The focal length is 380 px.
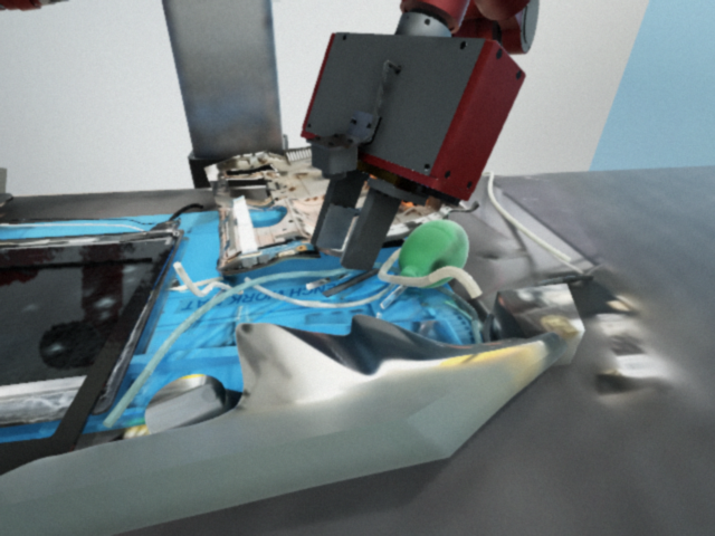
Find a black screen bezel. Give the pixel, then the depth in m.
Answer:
(93, 393), 0.223 m

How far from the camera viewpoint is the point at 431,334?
29.4 centimetres

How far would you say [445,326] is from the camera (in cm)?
30.4

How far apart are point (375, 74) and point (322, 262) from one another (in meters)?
0.185

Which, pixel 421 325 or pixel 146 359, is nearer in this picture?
pixel 146 359

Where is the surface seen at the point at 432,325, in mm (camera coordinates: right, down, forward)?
(60, 46, 304)

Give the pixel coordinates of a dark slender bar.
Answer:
(358, 278)

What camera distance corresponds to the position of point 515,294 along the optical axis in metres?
0.298

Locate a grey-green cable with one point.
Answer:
(151, 364)

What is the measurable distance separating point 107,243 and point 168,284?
3.24 inches

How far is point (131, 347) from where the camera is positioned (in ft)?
0.860

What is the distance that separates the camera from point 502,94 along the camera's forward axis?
8.80 inches

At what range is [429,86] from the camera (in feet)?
0.746

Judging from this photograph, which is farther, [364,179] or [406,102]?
[364,179]

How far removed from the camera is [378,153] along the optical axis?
9.97 inches

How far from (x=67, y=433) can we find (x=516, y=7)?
0.517 m

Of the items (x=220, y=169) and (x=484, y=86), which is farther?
(x=220, y=169)

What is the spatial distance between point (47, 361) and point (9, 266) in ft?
0.493

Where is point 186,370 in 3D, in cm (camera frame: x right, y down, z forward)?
(-11.9, 7.1, 26.3)

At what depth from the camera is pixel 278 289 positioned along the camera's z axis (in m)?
0.345
